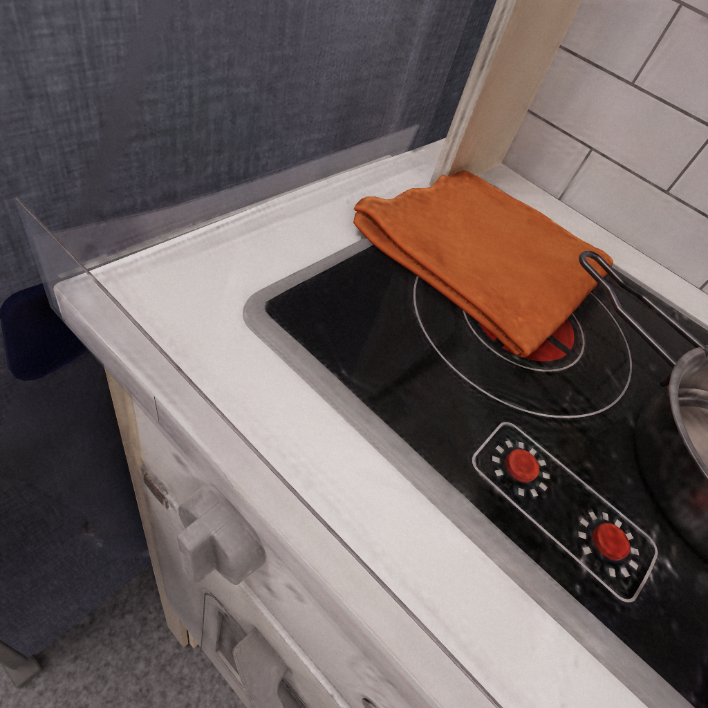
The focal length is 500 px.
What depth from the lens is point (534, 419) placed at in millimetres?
197

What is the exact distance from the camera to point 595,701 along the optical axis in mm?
142

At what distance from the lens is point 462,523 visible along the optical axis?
164mm

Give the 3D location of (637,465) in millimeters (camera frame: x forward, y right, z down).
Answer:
(194, 110, 43)

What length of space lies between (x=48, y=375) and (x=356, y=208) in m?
0.236

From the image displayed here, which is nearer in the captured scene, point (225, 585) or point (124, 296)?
point (124, 296)

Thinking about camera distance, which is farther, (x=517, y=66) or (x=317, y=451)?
(x=517, y=66)

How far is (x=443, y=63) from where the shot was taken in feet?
1.435

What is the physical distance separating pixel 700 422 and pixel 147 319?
0.233m

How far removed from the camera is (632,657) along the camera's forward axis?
0.148 meters

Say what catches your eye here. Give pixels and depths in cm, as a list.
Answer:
- silver metal pan [674,406]: 17.5 cm
- orange cloth [519,252]: 25.8 cm

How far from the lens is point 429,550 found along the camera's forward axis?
15.9 centimetres

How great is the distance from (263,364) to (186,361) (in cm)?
2.8

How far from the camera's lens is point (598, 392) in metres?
0.215

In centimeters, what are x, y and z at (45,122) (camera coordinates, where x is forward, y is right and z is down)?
(22.9, -14.1, -10.6)

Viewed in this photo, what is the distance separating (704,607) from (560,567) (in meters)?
0.050

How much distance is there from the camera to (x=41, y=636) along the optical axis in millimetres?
595

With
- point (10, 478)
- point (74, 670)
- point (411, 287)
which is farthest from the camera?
point (74, 670)
